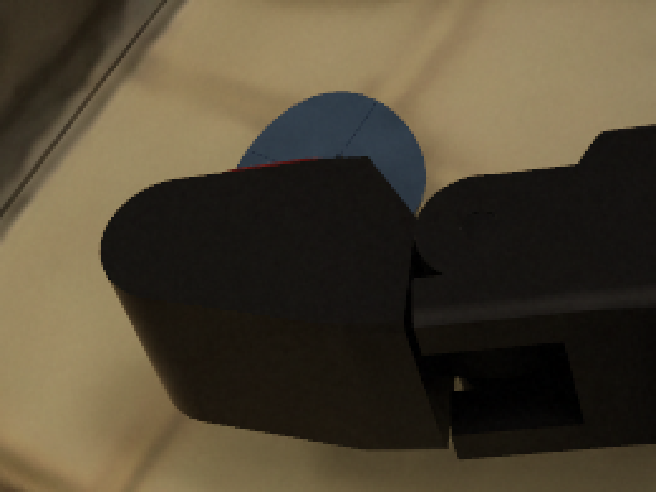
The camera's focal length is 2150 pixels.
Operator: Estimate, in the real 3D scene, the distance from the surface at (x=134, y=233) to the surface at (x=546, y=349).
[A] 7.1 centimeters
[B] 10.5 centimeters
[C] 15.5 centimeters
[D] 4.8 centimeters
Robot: A
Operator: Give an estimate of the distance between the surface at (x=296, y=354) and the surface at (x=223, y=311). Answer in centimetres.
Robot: 1.4 centimeters
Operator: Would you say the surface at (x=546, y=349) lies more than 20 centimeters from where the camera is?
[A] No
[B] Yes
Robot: B
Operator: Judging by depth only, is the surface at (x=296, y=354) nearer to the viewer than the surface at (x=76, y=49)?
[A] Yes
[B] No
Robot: A
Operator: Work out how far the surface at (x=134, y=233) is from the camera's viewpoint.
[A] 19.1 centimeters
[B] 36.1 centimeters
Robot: B
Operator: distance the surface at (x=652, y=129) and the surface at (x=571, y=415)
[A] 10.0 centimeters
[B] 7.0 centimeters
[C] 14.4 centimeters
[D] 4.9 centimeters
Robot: D
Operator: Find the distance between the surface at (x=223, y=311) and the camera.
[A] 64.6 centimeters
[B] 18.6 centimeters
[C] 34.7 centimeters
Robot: C
